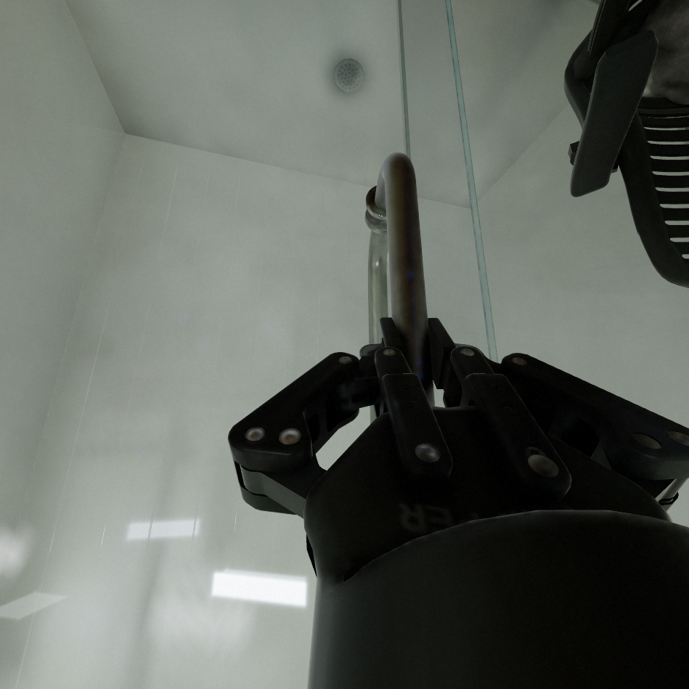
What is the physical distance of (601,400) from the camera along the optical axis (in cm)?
9.7

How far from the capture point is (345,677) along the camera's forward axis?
0.038m

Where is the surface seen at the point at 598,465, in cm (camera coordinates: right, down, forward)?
(6.5, 3.1, 7.8)

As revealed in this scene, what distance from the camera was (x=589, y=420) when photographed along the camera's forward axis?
9.8cm

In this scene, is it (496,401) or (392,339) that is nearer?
(496,401)

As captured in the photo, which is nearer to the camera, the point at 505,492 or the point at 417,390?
the point at 505,492

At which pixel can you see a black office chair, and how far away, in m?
[615,62], 0.341 m

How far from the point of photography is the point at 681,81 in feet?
1.597

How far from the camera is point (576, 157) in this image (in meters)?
0.466

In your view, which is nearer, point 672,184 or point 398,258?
point 398,258

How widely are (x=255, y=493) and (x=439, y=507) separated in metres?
0.052

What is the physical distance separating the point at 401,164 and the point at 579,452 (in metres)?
0.170

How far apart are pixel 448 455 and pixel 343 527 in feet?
0.096

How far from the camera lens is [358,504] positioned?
69 millimetres

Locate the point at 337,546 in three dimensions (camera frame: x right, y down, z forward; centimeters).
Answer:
(-0.1, 4.1, 6.2)

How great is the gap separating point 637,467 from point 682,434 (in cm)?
1.7

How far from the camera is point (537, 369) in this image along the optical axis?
0.373ft

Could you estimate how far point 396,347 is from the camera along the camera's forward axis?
0.444 ft
